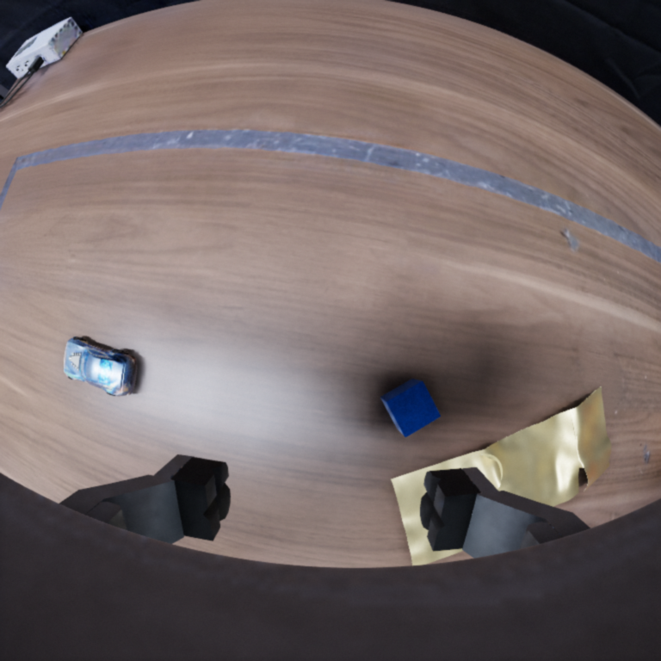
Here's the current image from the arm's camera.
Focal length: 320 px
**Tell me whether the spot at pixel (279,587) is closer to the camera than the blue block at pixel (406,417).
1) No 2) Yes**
2) Yes

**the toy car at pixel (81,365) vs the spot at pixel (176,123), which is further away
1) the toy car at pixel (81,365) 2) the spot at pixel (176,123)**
2) the spot at pixel (176,123)

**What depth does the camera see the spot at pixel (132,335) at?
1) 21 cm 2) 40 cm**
1) 21 cm

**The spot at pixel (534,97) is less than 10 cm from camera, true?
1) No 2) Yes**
1) No

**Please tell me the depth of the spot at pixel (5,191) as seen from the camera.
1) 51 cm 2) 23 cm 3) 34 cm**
2) 23 cm

